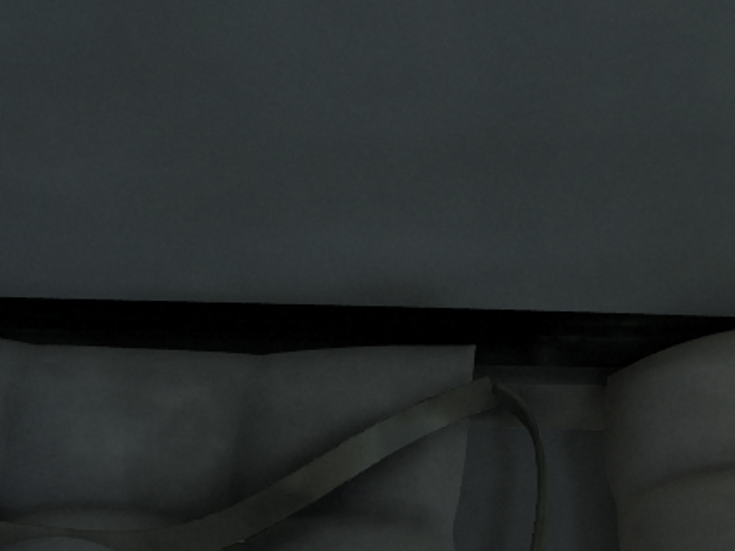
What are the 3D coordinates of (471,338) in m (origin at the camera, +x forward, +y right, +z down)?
(0.373, 0.036, 0.022)

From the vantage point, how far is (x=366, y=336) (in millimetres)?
374

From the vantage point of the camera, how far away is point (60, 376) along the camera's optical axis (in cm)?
32.2

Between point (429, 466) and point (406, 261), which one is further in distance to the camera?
point (406, 261)

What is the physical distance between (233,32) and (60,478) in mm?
134

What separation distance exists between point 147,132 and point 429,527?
0.138m

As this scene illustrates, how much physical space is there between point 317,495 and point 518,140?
11.4cm

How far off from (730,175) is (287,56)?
0.427 feet

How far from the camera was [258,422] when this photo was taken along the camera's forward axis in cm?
31.7

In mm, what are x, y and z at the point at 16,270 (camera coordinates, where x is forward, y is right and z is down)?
(347, -113, -2)

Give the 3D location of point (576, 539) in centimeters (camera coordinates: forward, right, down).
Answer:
(35.9, 7.1, 9.0)

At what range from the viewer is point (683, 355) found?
331 millimetres

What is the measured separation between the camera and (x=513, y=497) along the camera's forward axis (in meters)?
0.372

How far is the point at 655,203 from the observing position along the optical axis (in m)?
0.319

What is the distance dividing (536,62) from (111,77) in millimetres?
115

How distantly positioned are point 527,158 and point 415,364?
2.86 inches

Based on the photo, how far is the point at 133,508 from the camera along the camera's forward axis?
300 mm

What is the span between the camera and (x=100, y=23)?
11.25 inches

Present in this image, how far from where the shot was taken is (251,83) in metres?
0.296
